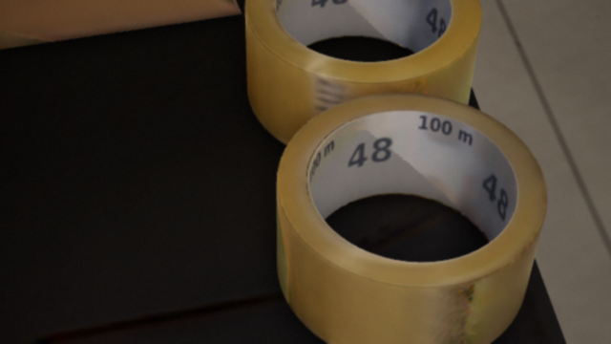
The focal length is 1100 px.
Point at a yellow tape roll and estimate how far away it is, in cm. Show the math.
Position in the image: (342, 299)
Opposite edges: (276, 218), (545, 218)
Apparent size = 545 − 276 = 269 px
Real size ≈ 9.9 cm
Depth = focal length × real size ÷ apparent size = 1100 × 9.9 ÷ 269 = 40.5 cm
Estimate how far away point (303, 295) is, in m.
0.419
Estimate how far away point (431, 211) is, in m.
0.476
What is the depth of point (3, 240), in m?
0.460
